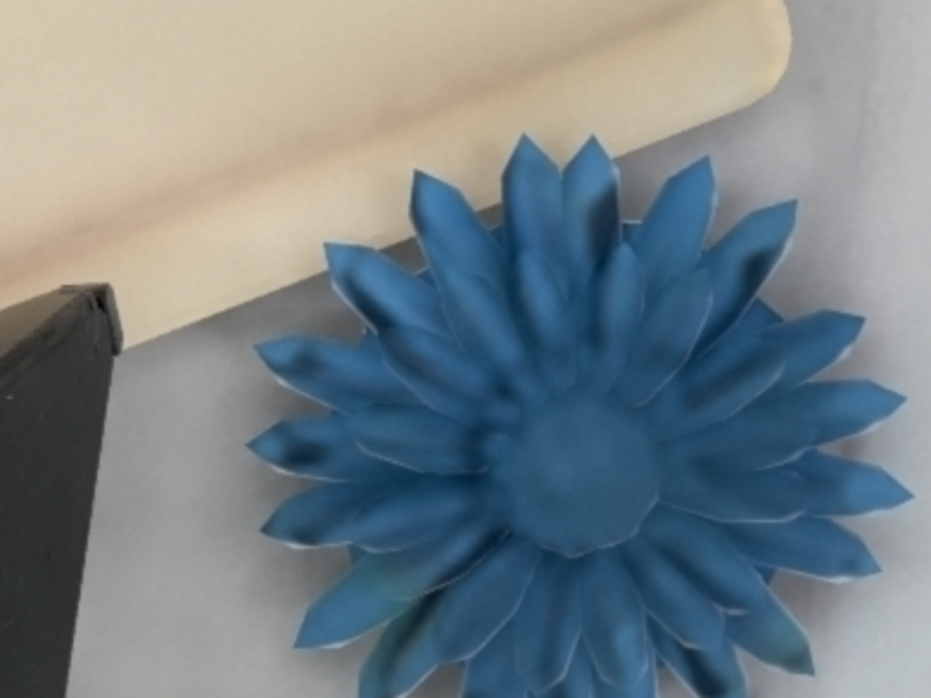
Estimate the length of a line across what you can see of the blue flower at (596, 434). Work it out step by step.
True size ≈ 5.0 cm
Edge pixels: (323, 591), (813, 311)
Size in the image = √((813 − 323)² + (591 − 311)²) = 564 px
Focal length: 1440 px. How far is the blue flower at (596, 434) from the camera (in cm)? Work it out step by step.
Distance = focal length × true size ÷ size in the image = 1440 × 5.0 ÷ 564 = 12.8 cm
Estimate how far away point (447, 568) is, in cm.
12.4
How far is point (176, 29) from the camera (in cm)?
12.7
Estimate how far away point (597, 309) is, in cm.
12.1
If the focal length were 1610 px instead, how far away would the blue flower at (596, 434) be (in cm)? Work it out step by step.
Distance = focal length × true size ÷ size in the image = 1610 × 5.0 ÷ 564 = 14.3 cm
